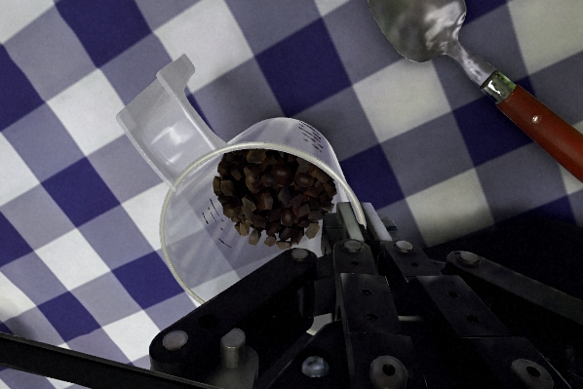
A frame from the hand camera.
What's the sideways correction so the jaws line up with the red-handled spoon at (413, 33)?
right: 4.0 centimetres
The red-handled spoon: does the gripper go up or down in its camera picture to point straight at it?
up
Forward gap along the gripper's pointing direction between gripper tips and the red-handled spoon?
approximately 7.0 centimetres
